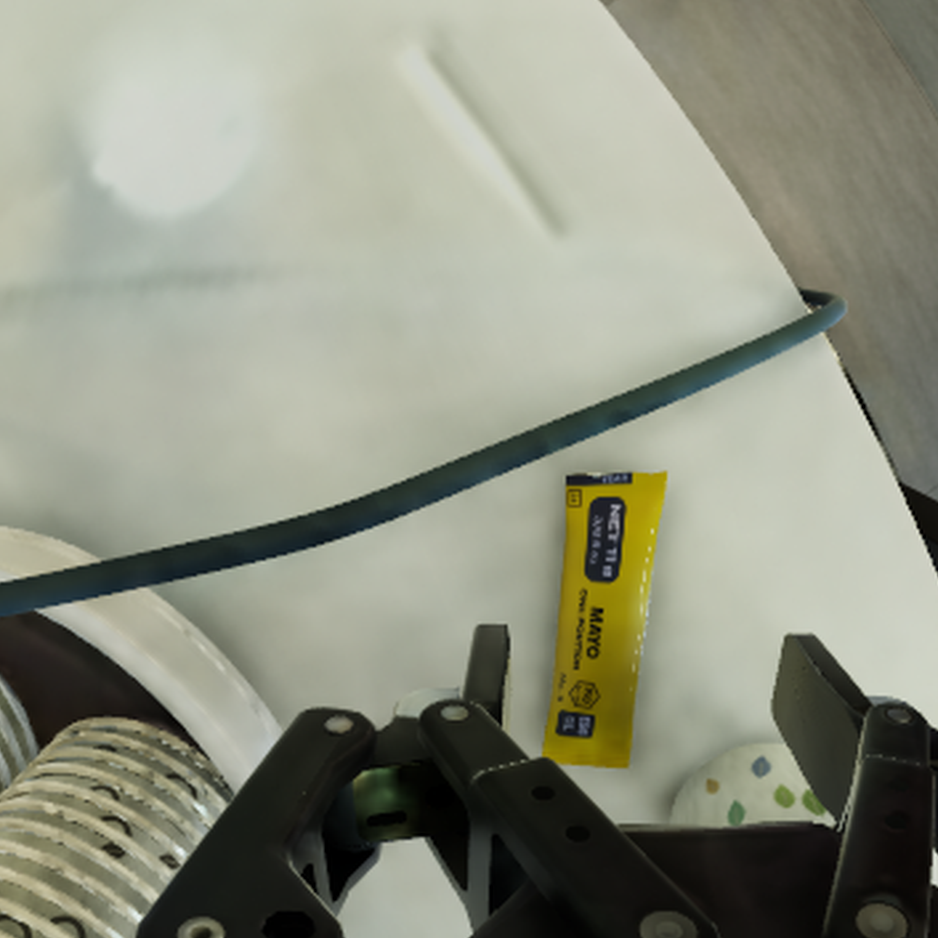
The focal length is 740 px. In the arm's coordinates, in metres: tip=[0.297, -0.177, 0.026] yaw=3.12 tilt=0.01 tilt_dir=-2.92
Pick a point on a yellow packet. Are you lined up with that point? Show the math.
Yellow packet: at (583, 721)
Going straight down, the gripper lands at: (618, 583)
Gap right in the picture ≈ -0.006 m
Gap up in the picture ≈ -0.048 m
Picture right, in the arm's axes = (cos(yaw), sin(yaw)) = (cos(3.12), sin(3.12)) = (-1.000, 0.022)
Picture up, in the arm's axes = (-sin(yaw), cos(yaw)) = (-0.022, -1.000)
Move = gap right × picture right + gap up × picture up = -0.006 × (-1.000, 0.022) + (-0.048) × (-0.022, -1.000) = (0.007, 0.048) m
Goal = tip + move = (0.297, -0.177) + (0.007, 0.048) = (0.304, -0.129) m
Length of the move = √(0.007² + 0.048²) = 0.049 m
Lined up (within 0.02 m)? 0.049 ≥ 0.02, so no
